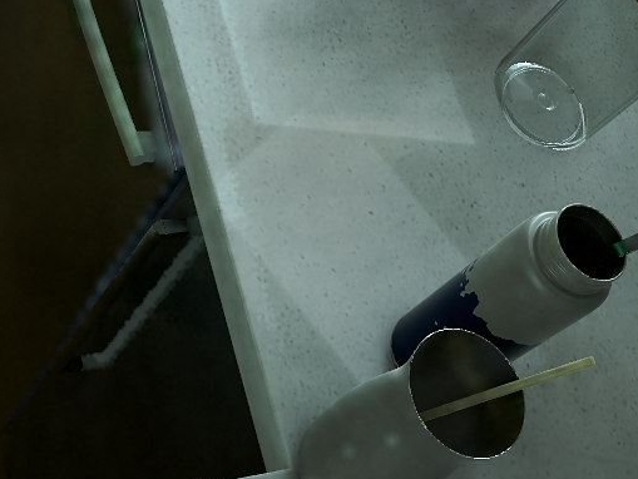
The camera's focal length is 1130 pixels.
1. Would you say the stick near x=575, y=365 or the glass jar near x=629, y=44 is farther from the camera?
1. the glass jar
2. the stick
1. the glass jar
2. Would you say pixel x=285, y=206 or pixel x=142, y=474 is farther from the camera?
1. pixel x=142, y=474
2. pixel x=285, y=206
1. pixel x=142, y=474
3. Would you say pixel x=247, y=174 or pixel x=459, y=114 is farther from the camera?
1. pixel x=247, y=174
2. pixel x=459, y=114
2. pixel x=459, y=114
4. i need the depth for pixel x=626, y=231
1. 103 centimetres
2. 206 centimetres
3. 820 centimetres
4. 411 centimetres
1. 103 centimetres
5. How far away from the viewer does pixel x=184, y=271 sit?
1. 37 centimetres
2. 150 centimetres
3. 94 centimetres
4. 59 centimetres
3. 94 centimetres
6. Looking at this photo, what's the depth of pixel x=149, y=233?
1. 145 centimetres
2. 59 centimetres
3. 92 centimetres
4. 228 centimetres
3. 92 centimetres
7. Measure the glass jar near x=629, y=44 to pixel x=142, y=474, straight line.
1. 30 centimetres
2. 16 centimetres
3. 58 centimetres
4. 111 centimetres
3. 58 centimetres
